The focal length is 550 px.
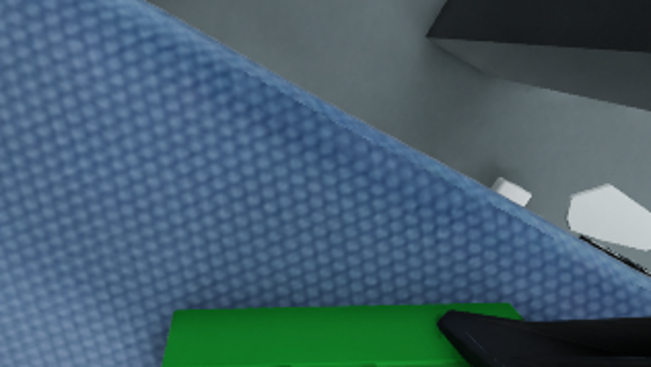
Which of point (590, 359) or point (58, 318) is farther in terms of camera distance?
point (58, 318)

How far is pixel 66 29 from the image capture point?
0.573 ft

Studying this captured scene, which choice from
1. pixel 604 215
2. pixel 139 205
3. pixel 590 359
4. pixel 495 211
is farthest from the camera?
pixel 604 215

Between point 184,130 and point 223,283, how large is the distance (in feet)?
0.196

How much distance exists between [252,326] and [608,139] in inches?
39.83

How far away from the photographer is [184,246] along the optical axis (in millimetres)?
200

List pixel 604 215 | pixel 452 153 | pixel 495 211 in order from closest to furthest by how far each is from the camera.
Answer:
pixel 495 211, pixel 604 215, pixel 452 153

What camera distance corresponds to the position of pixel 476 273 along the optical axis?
218mm

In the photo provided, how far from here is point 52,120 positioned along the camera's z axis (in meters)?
0.181

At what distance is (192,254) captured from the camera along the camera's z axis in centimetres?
20.1

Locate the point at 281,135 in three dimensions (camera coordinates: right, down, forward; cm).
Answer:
(-1.6, -1.7, 19.4)

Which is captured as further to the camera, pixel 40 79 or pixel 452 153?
pixel 452 153

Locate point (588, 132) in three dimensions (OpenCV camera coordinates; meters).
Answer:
(0.453, -0.085, 1.049)

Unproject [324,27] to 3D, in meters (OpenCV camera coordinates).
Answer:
(-0.006, -0.255, 0.938)

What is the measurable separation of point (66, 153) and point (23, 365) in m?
0.091

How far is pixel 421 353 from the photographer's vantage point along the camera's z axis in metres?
0.187

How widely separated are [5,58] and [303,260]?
0.410ft

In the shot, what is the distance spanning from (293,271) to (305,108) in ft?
0.199

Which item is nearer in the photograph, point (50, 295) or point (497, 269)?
point (50, 295)

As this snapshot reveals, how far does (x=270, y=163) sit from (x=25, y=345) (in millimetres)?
121

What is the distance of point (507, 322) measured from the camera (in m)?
0.197

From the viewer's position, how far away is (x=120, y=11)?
178mm

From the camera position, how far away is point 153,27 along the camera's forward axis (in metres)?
0.181
